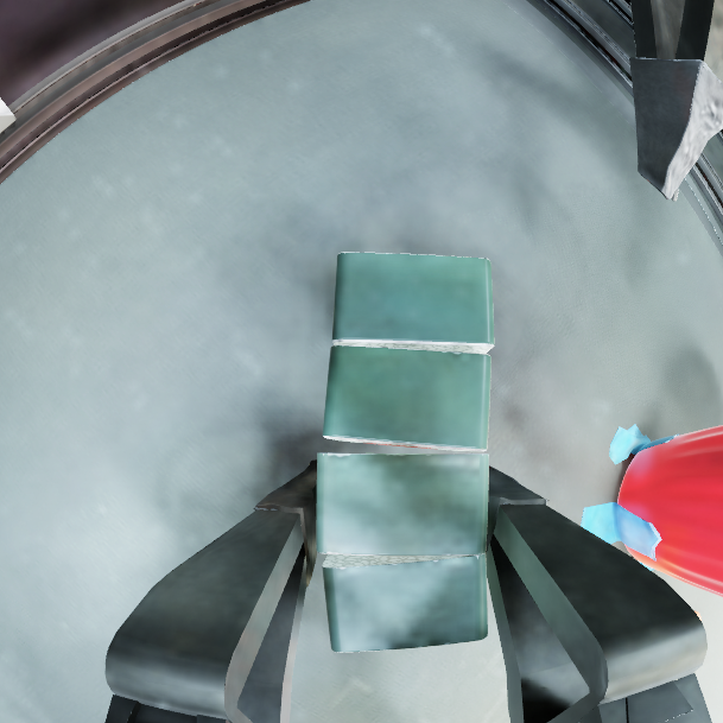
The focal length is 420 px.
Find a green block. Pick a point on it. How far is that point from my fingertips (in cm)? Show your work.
Where the fingertips would meet: pixel (397, 468), depth ≈ 12.1 cm
Green block: pixel (368, 489), depth ≈ 8.7 cm
Ahead = object depth - fingertip depth = 8.7 - 12.1 = -3.4 cm
Right of the fingertips ≈ -0.8 cm
Down from the fingertips ≈ -0.1 cm
Distance = sqrt(ahead^2 + right^2 + down^2) = sqrt((-3.4)^2 + (-0.8)^2 + (-0.1)^2) = 3.5 cm
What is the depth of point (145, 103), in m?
0.136
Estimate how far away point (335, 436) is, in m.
0.090
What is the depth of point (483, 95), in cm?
19.3
